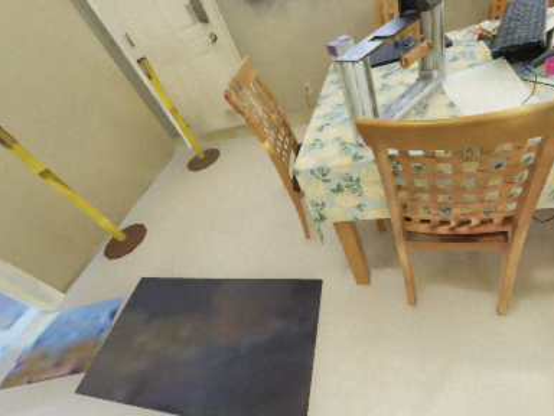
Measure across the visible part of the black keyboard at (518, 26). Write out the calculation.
True size ≈ 14.8 cm
Edges: (499, 26), (546, 26)
Size in the image = 546 - 499 = 47 px
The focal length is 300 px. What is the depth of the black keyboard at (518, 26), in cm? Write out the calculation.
Depth = focal length * true size / size in the image = 300 * 14.8 / 47 = 94.5 cm
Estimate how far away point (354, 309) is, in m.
1.369
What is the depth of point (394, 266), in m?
1.465
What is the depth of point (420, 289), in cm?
134.5
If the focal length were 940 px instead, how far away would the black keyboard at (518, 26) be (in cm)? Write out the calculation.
Depth = focal length * true size / size in the image = 940 * 14.8 / 47 = 296.0 cm
